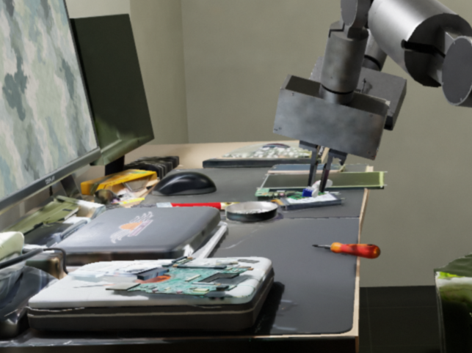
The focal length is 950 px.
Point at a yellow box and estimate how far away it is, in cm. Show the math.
Position in the image: (117, 181)
Opposite edges: (81, 194), (156, 173)
Apparent span = √((156 - 81)² + (194 - 173)²) = 78 px
Physical span ≈ 14.8 cm
Distance from the camera = focal length × physical span / apparent span = 950 × 14.8 / 78 = 180.3 cm
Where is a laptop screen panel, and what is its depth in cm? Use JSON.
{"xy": [365, 179], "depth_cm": 189.4}
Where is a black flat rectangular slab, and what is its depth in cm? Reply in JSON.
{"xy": [225, 162], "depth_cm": 210.2}
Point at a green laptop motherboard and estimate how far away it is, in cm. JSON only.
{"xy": [186, 274], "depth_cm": 115.1}
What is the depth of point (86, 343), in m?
1.066
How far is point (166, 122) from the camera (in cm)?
316.8
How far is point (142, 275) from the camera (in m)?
1.141
